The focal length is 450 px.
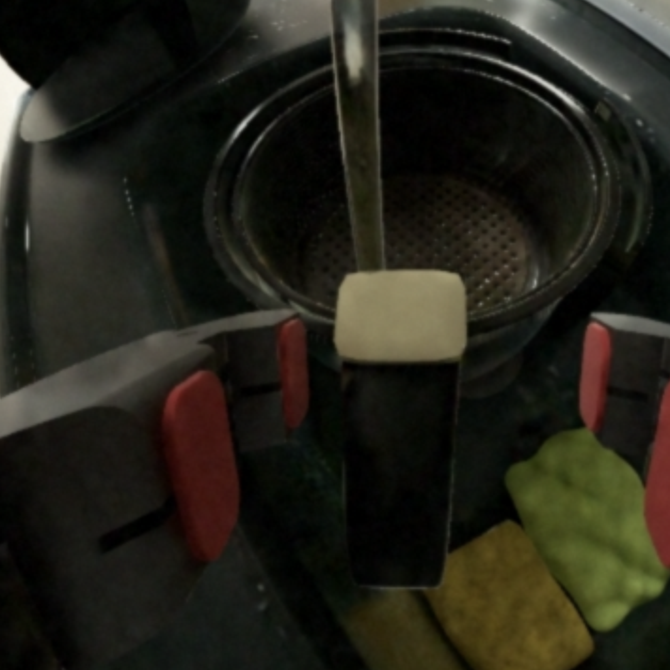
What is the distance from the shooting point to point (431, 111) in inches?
12.00

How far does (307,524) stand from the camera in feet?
0.63

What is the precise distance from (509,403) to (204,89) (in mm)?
319

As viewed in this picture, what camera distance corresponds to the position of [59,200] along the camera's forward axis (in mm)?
292

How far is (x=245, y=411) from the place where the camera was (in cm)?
13.5

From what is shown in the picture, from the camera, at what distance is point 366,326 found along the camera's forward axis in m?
0.16

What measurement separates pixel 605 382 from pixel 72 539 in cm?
13.6

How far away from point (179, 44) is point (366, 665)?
429 mm

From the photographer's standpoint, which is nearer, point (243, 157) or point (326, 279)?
point (243, 157)

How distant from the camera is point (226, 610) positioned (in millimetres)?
156

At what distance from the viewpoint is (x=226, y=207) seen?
0.26 m

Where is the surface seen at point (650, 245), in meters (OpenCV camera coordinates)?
(0.203, -0.070, 0.245)

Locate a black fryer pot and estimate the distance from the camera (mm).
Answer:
[627,206], 193 mm

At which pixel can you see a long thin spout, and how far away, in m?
(362, 34), 0.081 m

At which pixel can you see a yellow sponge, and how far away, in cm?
(499,588), 20.9 cm

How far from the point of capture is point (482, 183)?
1.086 feet

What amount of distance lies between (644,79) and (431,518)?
328mm

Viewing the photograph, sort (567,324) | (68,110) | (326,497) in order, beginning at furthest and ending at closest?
1. (68,110)
2. (567,324)
3. (326,497)

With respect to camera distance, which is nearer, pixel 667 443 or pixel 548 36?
pixel 667 443

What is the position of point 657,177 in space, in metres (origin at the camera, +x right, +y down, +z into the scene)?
(0.191, -0.110, 0.221)
